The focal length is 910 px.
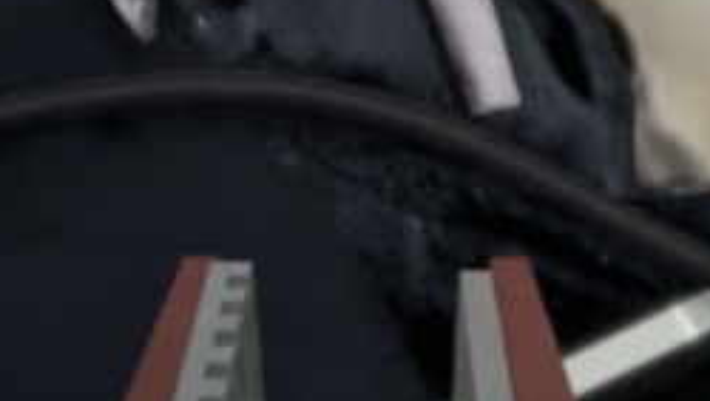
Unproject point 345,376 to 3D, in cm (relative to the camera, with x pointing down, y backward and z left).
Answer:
(3.0, -15.7, 0.2)

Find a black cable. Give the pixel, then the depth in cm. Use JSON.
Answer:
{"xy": [7, 112], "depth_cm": 16.4}

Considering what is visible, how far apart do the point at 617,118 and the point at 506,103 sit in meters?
0.022

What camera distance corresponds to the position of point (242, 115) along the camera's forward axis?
17.2cm

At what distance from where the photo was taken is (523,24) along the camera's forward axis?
0.587 feet

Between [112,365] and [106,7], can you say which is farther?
[106,7]

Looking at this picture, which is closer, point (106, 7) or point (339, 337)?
point (339, 337)

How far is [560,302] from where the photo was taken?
161mm

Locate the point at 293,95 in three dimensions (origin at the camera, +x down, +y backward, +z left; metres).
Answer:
(-0.019, -0.167, 0.011)

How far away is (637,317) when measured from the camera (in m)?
0.161

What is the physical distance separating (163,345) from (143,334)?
0.269 feet

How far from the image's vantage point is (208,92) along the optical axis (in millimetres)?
167

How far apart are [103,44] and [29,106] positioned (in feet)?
0.067

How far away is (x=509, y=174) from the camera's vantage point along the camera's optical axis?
16.4cm

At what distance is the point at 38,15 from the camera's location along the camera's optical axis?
0.179 metres

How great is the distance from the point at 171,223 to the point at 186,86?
0.025 metres

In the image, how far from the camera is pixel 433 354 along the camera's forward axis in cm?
15.8
